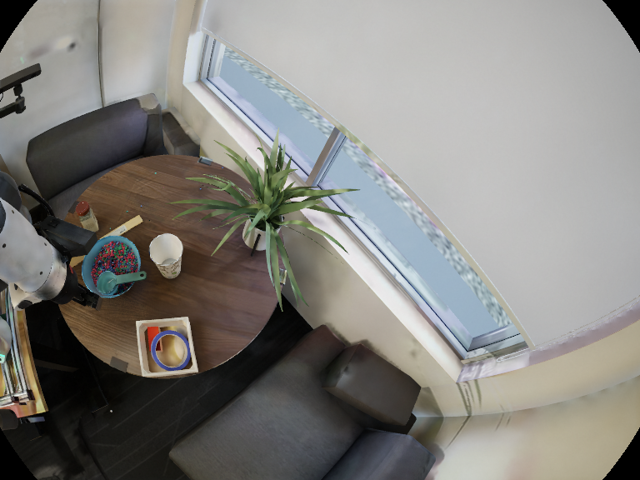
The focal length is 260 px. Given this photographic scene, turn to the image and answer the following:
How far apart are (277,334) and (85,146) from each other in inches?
71.67

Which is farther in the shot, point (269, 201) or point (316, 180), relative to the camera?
point (316, 180)

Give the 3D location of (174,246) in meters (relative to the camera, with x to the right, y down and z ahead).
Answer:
(-0.378, 0.016, 0.592)

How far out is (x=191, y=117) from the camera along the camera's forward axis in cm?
150.4

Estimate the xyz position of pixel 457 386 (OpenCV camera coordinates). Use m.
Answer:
(0.694, 0.736, 1.010)

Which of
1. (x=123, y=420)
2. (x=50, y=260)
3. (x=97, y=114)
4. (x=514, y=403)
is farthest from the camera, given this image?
(x=97, y=114)

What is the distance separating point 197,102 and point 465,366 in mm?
2215

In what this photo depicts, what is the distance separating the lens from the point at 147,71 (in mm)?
1351

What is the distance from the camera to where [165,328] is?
1.744ft

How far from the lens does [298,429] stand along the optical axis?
1032 millimetres

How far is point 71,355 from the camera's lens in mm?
850

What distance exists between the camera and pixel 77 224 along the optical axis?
536 mm

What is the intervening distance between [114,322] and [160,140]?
5.045ft

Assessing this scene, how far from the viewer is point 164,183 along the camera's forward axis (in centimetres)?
74.7

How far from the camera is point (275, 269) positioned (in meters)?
0.608

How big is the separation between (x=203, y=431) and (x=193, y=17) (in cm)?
227.5

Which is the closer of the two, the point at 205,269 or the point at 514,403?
the point at 205,269

